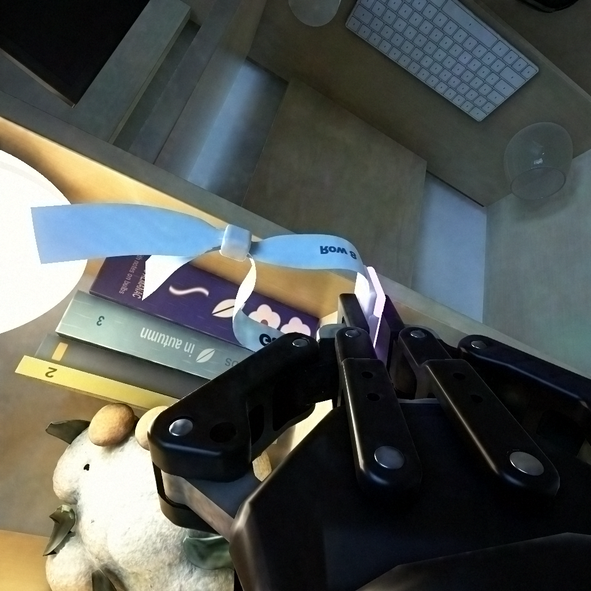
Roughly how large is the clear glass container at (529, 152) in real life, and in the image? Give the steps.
Physical span: about 12.0 cm
Opposite edges: (538, 123), (538, 199)
Span in pixels = 199 - 123 = 76 px
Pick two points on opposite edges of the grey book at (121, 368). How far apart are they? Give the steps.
Physical span: about 2.0 cm
Opposite edges: (118, 381), (125, 356)
Span in pixels = sqrt((125 - 118)^2 + (381 - 356)^2) = 26 px
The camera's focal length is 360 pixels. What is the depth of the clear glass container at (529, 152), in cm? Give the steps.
Distance = focal length * physical span / span in pixels = 360 * 12.0 / 76 = 56.8 cm
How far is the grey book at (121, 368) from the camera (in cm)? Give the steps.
Distance = focal length * physical span / span in pixels = 360 * 2.0 / 26 = 27.7 cm
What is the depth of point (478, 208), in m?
0.826
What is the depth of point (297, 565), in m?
0.057
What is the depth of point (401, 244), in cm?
63.3
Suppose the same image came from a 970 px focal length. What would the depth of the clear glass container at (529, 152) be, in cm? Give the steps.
Distance = focal length * physical span / span in pixels = 970 * 12.0 / 76 = 153.2 cm
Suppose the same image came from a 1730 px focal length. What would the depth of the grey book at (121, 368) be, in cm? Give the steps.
Distance = focal length * physical span / span in pixels = 1730 * 2.0 / 26 = 133.1 cm
